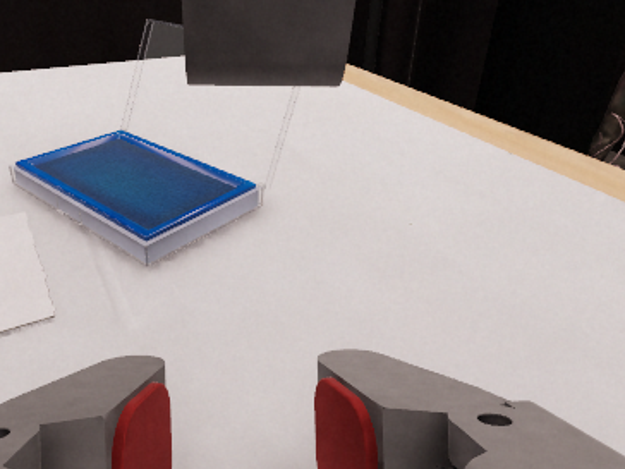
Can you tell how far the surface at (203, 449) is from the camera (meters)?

0.176m

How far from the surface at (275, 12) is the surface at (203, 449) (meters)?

0.138m

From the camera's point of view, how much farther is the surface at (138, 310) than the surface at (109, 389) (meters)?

0.108m

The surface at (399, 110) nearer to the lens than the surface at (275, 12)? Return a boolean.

false

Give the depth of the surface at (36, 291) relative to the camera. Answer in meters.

0.231m

